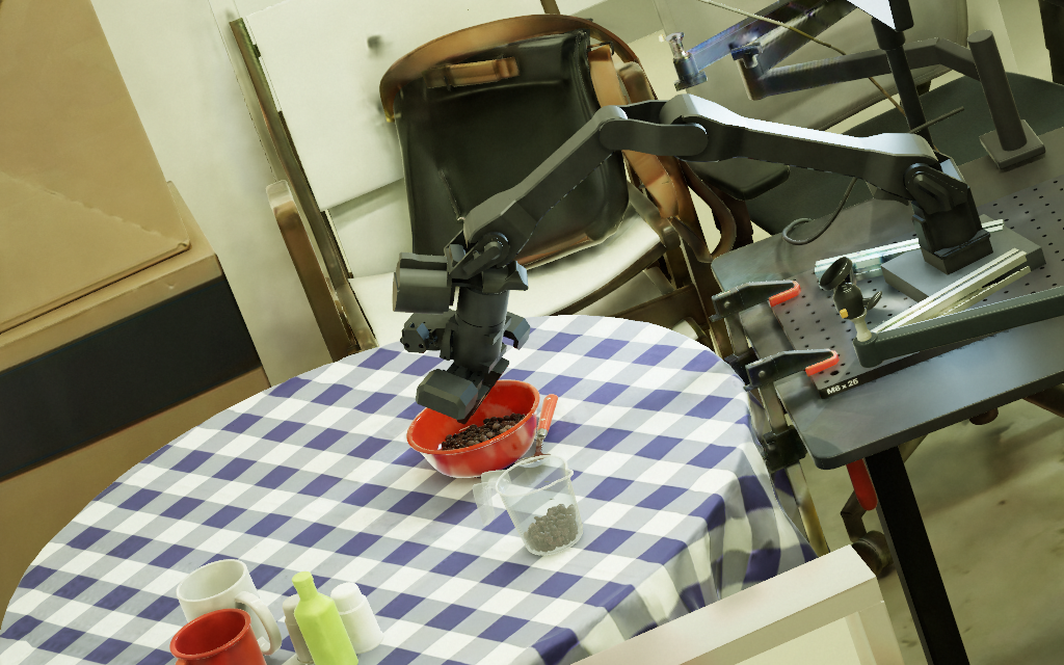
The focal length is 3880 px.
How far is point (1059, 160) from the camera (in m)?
4.651
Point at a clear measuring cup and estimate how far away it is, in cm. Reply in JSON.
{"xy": [551, 526], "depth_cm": 423.5}
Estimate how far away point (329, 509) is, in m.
4.531
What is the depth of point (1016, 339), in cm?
428.6
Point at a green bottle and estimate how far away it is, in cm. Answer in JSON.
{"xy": [323, 650], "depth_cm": 415.5}
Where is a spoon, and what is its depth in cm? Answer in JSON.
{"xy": [548, 406], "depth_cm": 455.4}
